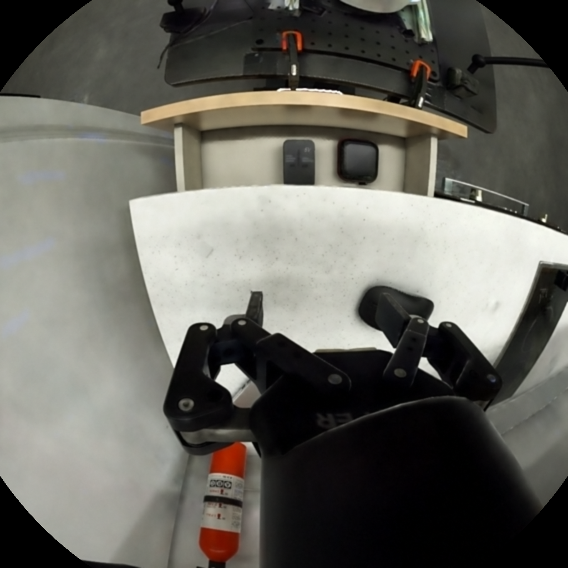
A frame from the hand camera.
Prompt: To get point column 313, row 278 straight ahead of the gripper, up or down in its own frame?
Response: down

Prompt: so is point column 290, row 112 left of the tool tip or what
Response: yep

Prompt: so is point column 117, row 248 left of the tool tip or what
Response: yep

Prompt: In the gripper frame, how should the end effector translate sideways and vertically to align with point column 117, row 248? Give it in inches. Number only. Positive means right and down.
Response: -11.0, -0.5

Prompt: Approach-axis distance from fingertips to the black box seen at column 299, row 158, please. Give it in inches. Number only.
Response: 8.3

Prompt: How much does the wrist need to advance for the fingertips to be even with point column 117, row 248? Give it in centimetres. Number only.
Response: 14.8

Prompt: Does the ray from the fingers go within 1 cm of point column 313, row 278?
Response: nope

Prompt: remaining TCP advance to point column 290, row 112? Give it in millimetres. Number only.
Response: 166

